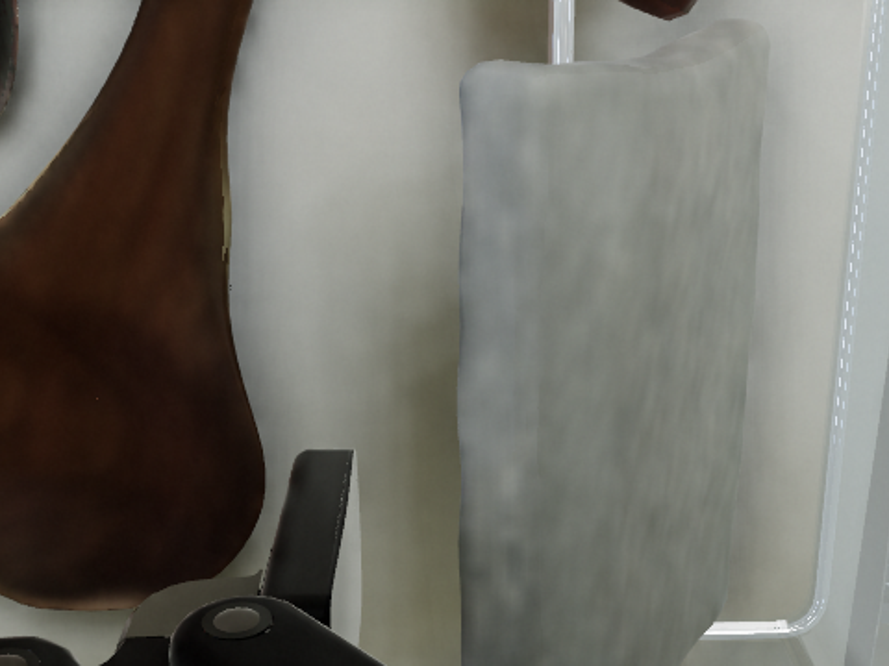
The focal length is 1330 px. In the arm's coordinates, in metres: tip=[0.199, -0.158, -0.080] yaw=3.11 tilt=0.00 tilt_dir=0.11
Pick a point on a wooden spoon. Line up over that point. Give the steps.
Wooden spoon: at (39, 376)
Spot straight below the gripper: (671, 415)
Error right in the image ≈ -0.100 m
Error up in the image ≈ -0.007 m, ignoring height (the point only appears above the landing spot because of the viewpoint)
Image right, in the arm's axes = (cos(yaw), sin(yaw)) = (cos(3.11), sin(3.11)) = (-1.000, 0.032)
Image up, in the arm's axes = (-sin(yaw), cos(yaw)) = (-0.032, -1.000)
Move = error right * image right + error up * image up = -0.100 * (-1.000, 0.032) + (-0.007) * (-0.032, -1.000) = (0.100, 0.004) m
New position = tip + move = (0.199, -0.158) + (0.100, 0.004) = (0.299, -0.154) m
Distance to move = sqrt(0.100^2 + 0.004^2) = 0.100 m
Lined up to begin with (within 0.02 m)? 0.100 >= 0.02, so no
